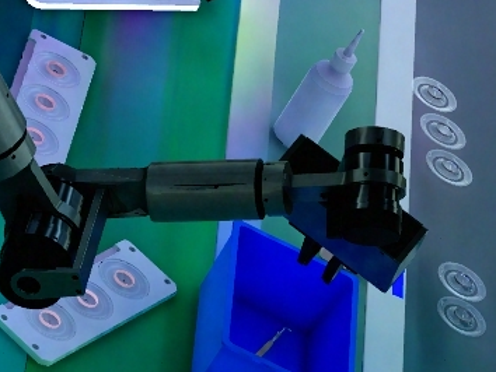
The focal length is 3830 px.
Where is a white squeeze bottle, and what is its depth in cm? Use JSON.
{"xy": [313, 102], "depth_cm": 391.0}
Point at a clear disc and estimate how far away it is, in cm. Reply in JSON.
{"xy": [444, 132], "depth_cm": 409.7}
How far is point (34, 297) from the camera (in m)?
3.256
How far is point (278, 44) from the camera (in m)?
4.092
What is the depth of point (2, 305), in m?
3.537
